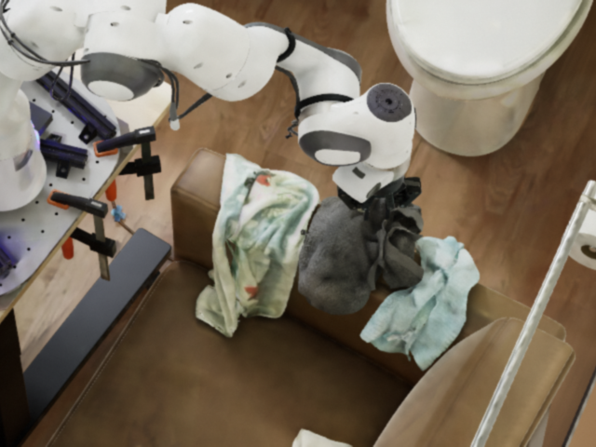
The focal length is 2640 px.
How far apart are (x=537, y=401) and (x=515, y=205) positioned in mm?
1189

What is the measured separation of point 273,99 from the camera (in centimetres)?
539.0

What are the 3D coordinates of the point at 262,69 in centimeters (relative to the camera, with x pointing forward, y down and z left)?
(389.0, -22.7, 5.3)

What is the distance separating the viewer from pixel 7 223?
172.88 inches

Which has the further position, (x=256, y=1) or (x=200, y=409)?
(x=256, y=1)

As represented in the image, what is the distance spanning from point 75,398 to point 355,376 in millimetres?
705

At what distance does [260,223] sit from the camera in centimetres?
444.8

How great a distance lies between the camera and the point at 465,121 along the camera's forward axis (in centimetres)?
524.2

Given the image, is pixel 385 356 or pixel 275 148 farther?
pixel 275 148

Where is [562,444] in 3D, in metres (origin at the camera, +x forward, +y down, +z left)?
(5.047, 0.423, -0.506)

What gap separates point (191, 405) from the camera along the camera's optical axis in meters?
4.532

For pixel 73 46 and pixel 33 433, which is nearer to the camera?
pixel 73 46

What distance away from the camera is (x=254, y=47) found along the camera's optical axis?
12.727ft

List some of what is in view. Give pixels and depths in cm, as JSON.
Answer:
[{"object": "light blue cloth", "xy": [445, 291], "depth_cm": 437.0}]

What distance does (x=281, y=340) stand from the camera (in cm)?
461.5

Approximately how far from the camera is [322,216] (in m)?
4.381

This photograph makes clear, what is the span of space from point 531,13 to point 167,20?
4.227ft

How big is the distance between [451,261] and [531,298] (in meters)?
0.840
